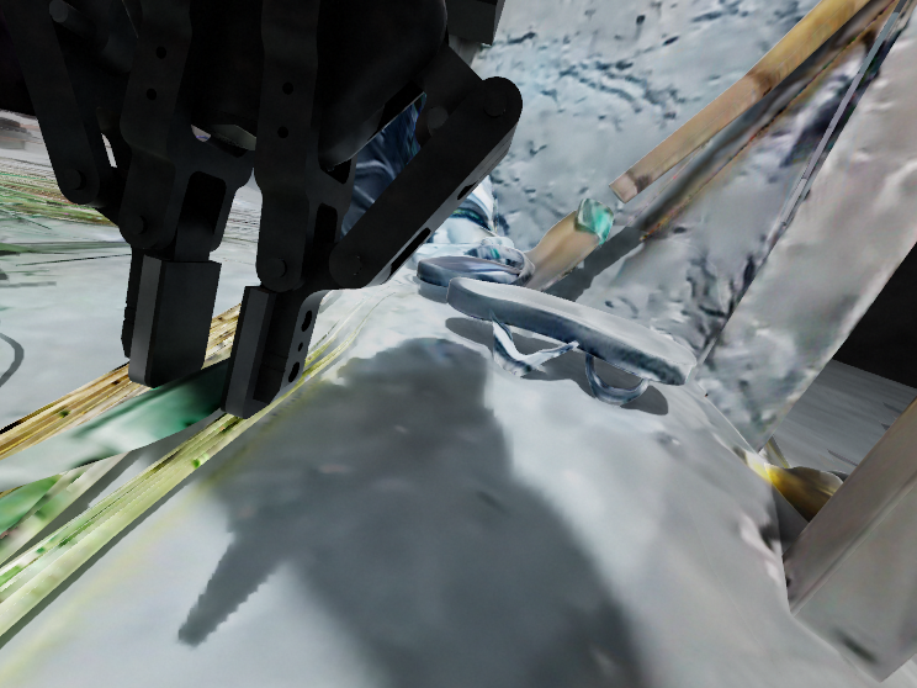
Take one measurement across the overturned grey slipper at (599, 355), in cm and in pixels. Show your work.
Actual size ≈ 20.7 cm
Edge pixels: (461, 313), (687, 382)
Size in the image = √((687 - 461)² + (382 - 313)²) = 236 px
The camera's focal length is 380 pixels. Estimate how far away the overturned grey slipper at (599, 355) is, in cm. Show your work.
Depth = focal length × actual size / size in the image = 380 × 20.7 / 236 = 33.3 cm
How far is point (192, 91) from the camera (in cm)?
8.8
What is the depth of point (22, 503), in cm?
13.1
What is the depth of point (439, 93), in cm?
9.0
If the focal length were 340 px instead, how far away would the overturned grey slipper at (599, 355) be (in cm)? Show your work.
Depth = focal length × actual size / size in the image = 340 × 20.7 / 236 = 29.8 cm
